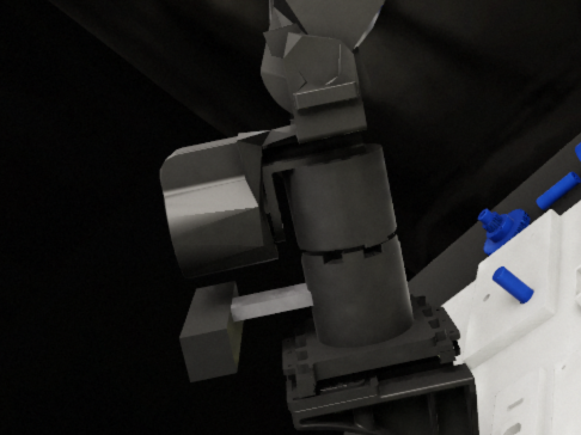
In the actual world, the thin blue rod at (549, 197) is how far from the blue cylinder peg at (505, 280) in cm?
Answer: Approx. 17.6 cm.
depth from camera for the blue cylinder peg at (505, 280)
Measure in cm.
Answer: Approx. 70.0 cm.
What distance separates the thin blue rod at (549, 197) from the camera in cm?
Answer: Approx. 83.5 cm.
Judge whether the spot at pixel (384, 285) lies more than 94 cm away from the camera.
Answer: No.
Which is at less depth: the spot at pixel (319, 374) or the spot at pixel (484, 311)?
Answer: The spot at pixel (319, 374).
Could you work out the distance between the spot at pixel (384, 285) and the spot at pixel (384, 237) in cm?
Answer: Approx. 2.6 cm.
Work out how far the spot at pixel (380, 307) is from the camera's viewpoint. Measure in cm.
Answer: Approx. 43.4 cm.
